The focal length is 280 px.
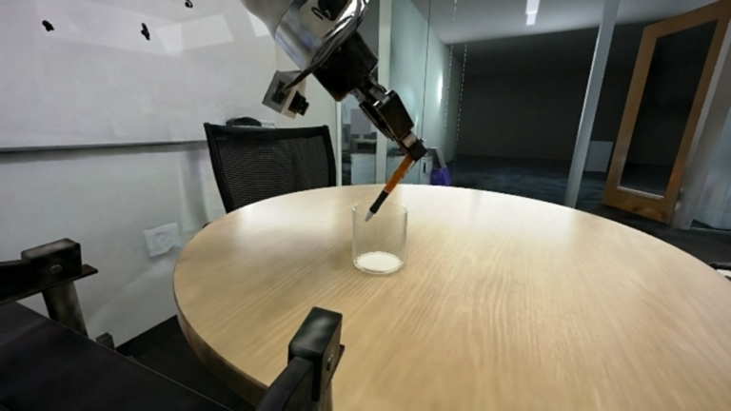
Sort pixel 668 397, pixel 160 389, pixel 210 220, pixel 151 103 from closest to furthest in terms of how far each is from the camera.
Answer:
pixel 160 389, pixel 668 397, pixel 151 103, pixel 210 220

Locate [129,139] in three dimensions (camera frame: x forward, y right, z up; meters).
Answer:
(1.036, -0.866, 0.243)

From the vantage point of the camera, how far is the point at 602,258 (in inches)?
18.37

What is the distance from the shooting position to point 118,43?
971 millimetres

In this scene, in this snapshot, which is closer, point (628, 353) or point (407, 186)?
point (628, 353)

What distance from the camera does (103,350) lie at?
0.161 metres

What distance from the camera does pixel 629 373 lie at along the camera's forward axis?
245 millimetres

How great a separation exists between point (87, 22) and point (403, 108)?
118.6 cm

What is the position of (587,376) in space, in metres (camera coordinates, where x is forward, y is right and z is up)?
(0.242, 0.190, -0.146)

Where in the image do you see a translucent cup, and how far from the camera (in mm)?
[386, 228], 381 mm

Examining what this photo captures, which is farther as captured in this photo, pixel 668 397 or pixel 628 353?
pixel 628 353

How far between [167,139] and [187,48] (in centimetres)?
39.1

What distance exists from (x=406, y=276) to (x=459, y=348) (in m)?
0.139

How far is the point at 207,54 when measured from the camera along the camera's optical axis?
1.248m

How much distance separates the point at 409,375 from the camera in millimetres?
240

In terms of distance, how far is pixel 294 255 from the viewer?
46.2cm

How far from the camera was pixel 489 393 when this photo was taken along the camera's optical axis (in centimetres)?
22.5

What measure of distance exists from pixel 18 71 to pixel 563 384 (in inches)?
53.65
